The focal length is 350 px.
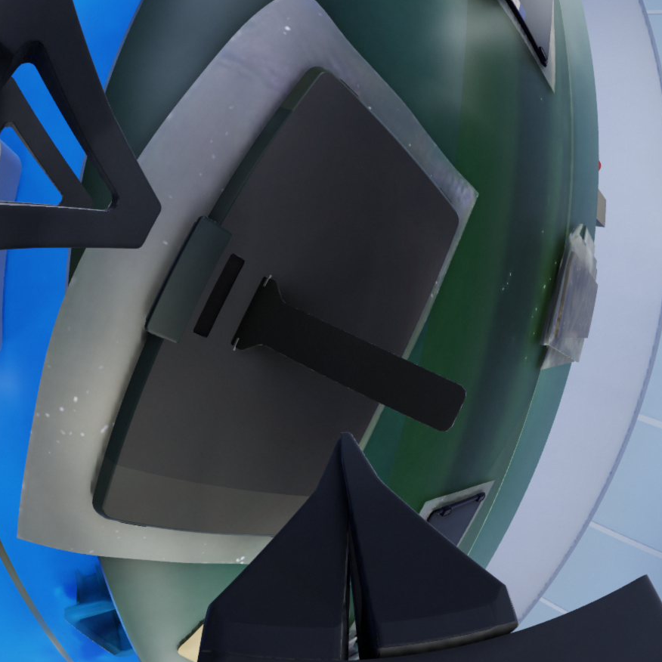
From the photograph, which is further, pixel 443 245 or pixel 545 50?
pixel 545 50

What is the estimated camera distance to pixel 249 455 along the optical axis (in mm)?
225

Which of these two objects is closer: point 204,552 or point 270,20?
point 270,20

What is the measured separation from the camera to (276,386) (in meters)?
0.224

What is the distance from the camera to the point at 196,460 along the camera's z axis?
20.1cm

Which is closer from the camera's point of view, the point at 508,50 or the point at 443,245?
the point at 443,245

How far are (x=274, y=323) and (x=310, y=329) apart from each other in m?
0.021

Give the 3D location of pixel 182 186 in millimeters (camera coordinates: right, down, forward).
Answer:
(-84, -81, 172)

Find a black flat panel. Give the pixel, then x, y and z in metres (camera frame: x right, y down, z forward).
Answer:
(309, 204), at (-0.013, -0.078, 0.205)

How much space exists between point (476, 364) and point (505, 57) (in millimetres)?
433

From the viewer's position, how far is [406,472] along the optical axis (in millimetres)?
389

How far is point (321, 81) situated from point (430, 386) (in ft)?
0.654

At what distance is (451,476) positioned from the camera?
1.549ft

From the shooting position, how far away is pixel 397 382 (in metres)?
0.181

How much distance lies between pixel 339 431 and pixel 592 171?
89.3 centimetres

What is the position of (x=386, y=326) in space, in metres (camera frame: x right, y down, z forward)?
(0.044, -0.003, 0.272)

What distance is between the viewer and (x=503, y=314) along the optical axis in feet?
1.443

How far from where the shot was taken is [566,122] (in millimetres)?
492
